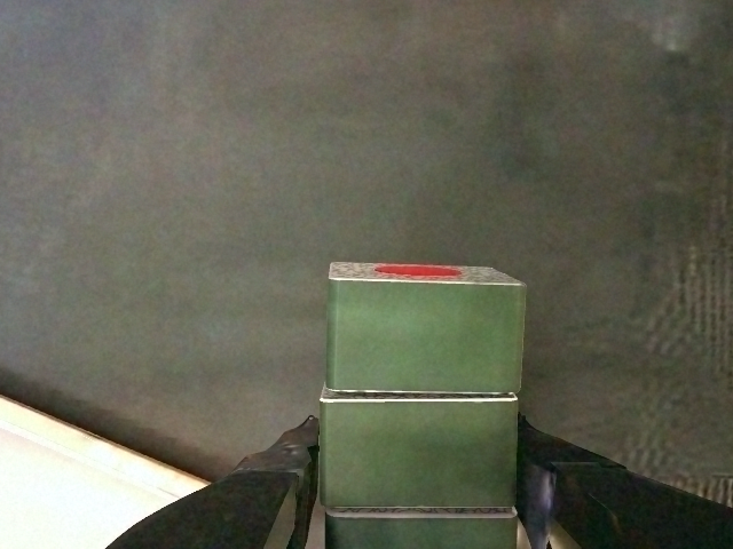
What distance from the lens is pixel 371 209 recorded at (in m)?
0.211

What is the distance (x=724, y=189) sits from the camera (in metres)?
0.212

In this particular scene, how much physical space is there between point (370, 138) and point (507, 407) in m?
0.113

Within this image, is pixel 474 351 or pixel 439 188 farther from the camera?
pixel 439 188

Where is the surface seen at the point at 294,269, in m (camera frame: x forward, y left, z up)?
(0.212, 0.023, 0.002)

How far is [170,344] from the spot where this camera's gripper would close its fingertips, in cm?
9.8

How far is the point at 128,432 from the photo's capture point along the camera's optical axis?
0.218 metres

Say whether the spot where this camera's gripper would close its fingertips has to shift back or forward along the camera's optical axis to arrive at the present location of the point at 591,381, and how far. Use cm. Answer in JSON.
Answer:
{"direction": "forward", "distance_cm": 6.5}

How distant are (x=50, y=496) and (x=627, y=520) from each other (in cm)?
19.4

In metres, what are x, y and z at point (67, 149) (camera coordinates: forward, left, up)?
(0.206, 0.096, 0.040)

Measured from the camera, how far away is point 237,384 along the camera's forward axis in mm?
217

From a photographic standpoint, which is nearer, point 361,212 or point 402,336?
point 402,336

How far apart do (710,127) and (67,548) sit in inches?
10.00

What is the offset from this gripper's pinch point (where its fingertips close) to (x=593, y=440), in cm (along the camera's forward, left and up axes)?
(6.8, -6.7, -1.6)

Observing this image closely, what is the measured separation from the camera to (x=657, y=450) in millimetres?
222

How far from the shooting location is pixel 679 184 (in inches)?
8.33

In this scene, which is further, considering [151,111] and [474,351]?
[151,111]

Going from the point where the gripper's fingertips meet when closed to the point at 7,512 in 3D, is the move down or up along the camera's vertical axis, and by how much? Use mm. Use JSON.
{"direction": "down", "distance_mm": 41}

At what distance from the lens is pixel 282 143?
0.680ft

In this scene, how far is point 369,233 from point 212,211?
0.051 meters

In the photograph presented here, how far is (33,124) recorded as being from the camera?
205 millimetres

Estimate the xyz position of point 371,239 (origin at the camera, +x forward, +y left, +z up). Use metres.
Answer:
(0.212, -0.002, 0.011)

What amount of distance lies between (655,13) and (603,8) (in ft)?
0.054

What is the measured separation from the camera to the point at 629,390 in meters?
0.220

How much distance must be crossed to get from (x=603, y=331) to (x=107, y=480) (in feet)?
0.567
